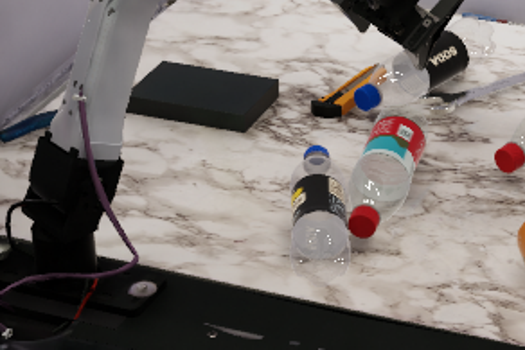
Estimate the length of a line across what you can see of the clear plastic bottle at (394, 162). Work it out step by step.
Physical size: about 6.1 cm
Opposite edges: (363, 149), (413, 171)
Size in pixels = sqrt((413 - 363)^2 + (171 - 149)^2) = 55 px
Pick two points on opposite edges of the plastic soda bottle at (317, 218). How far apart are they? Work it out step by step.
Physical size: about 5.8 cm
Opposite edges: (291, 218), (347, 218)
Size in pixels = 347 - 291 = 56 px
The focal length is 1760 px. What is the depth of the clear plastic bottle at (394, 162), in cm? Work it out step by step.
Depth = focal length * physical size / size in pixels = 1760 * 6.1 / 55 = 195.2 cm
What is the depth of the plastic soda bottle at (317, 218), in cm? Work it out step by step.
Depth = focal length * physical size / size in pixels = 1760 * 5.8 / 56 = 182.3 cm
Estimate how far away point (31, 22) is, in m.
2.24
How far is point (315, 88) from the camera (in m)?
2.23
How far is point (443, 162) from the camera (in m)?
2.06
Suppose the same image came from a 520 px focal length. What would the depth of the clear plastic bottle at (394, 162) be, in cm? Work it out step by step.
Depth = focal length * physical size / size in pixels = 520 * 6.1 / 55 = 57.7 cm
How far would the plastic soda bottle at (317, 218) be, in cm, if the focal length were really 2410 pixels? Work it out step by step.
Depth = focal length * physical size / size in pixels = 2410 * 5.8 / 56 = 249.6 cm
